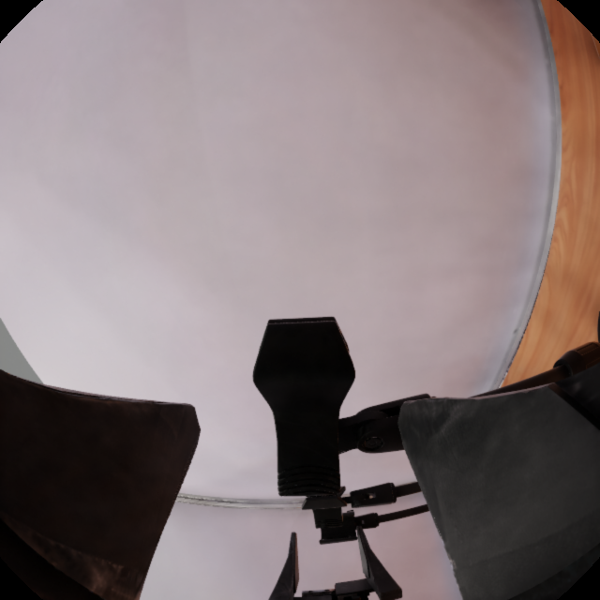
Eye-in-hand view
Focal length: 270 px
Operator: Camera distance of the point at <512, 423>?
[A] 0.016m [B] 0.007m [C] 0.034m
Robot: [C] 0.034m
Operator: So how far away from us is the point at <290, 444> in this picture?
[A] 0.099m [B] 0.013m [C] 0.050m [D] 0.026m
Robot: [A] 0.099m
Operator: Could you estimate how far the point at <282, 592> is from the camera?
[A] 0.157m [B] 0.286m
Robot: [A] 0.157m
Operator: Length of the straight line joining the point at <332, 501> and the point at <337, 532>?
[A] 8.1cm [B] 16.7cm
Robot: [B] 16.7cm
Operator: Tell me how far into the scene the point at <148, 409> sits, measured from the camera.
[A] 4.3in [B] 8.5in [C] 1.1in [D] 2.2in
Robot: [D] 2.2in
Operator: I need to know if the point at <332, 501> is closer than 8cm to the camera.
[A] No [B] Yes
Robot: [A] No
